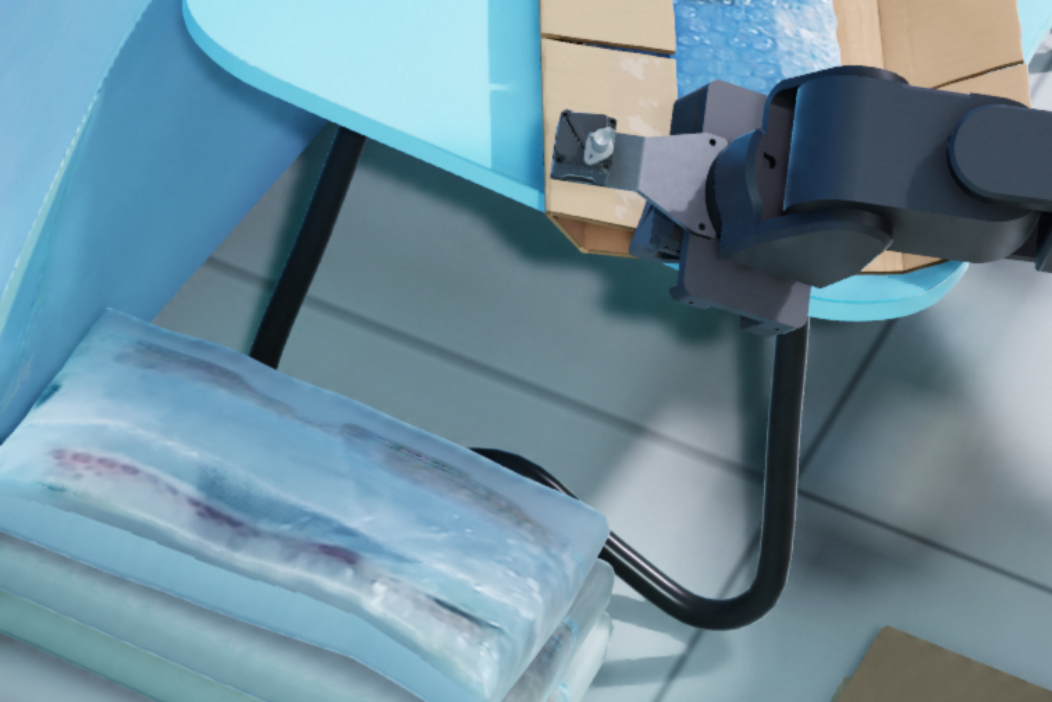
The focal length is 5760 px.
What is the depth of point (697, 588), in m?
2.870
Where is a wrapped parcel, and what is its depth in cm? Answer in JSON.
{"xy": [430, 550], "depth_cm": 269.4}
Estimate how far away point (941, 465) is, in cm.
296.3
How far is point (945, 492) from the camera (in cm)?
294.9
